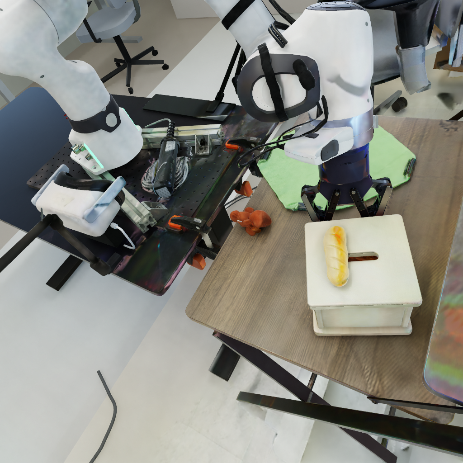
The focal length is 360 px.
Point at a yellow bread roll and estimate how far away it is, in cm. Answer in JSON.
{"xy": [337, 250], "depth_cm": 51.7}
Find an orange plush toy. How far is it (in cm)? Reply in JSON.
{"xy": [242, 218], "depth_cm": 74.1}
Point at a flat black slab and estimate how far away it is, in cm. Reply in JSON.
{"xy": [168, 104], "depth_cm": 114.4}
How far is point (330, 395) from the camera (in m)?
1.17
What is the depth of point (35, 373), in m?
1.54
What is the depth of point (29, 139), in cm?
126.4
